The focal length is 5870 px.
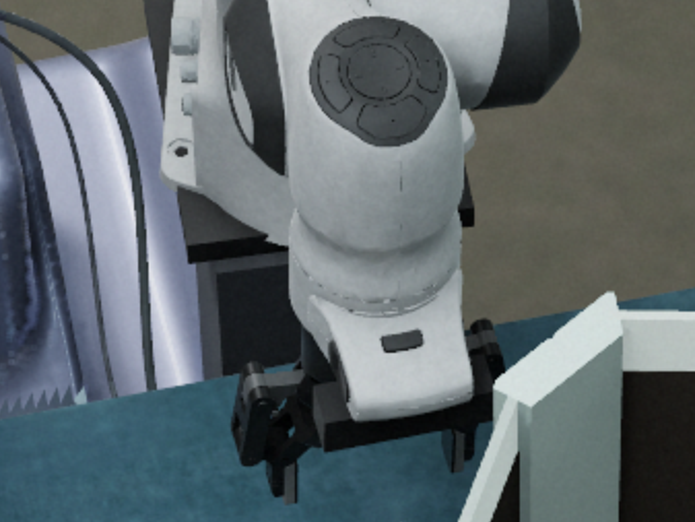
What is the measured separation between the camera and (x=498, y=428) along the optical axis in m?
2.090

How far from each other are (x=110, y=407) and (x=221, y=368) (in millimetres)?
152

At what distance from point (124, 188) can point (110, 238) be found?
0.043 meters

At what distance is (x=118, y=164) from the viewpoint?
3959mm

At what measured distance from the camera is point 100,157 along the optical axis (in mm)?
3964

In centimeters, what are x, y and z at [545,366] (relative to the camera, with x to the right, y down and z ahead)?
(7.1, 3.8, 210.7)

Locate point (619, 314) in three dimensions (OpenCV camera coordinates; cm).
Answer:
(9.8, 1.9, 212.1)

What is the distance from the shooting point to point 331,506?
3.338 metres

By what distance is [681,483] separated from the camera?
219.7 centimetres

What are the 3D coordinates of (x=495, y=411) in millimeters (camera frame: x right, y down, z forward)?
(53, 54, 2112)

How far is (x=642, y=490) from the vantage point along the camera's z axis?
2.199 meters

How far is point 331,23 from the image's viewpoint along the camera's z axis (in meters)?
2.929

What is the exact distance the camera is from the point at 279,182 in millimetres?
3417

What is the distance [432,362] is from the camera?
2.979 metres
